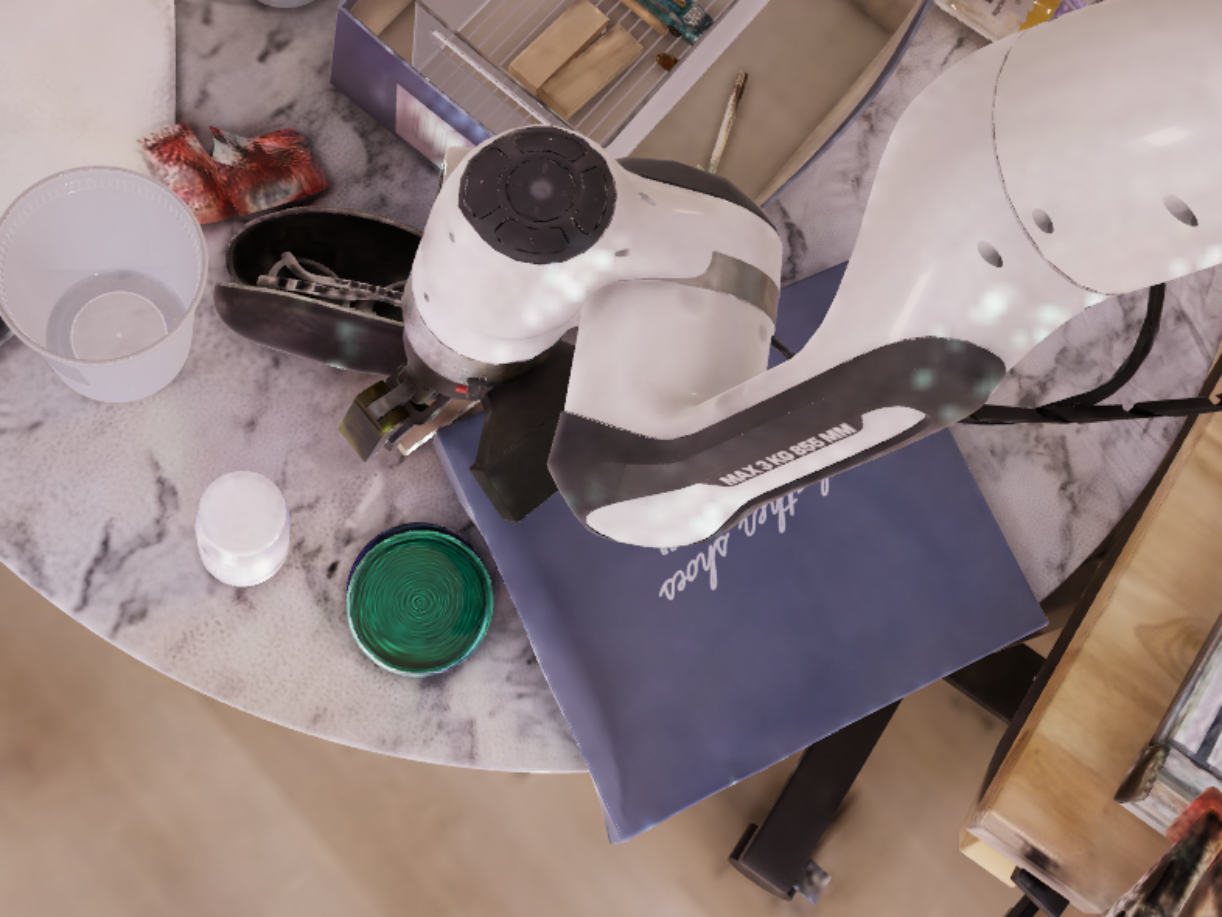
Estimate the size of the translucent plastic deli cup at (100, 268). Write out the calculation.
Actual size ~ 13.7 cm
Opposite edges: (21, 192), (188, 353)
Size in pixels = sqrt((188 - 21)**2 + (353 - 192)**2) = 232 px
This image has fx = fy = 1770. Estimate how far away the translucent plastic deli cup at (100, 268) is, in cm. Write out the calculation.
Depth = focal length * actual size / size in pixels = 1770 * 13.7 / 232 = 104.5 cm
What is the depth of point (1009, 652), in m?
1.84
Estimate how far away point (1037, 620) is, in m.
1.14
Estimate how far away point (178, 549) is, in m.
1.07
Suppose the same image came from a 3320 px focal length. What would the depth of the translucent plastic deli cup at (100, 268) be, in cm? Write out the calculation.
Depth = focal length * actual size / size in pixels = 3320 * 13.7 / 232 = 196.1 cm
